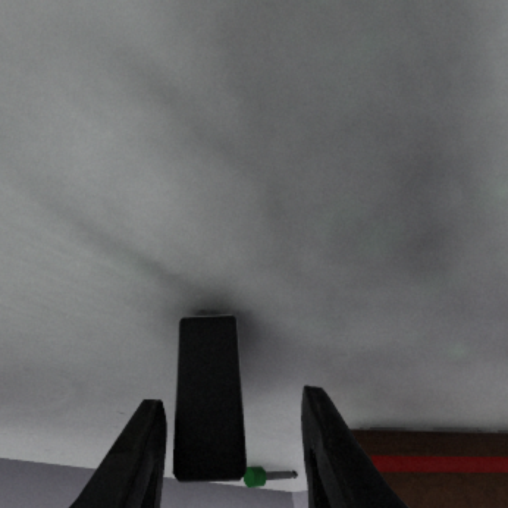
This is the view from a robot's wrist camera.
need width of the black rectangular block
18 millimeters
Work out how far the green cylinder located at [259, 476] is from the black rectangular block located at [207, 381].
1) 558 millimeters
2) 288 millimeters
2
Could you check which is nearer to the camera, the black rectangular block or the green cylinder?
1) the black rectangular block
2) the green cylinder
1
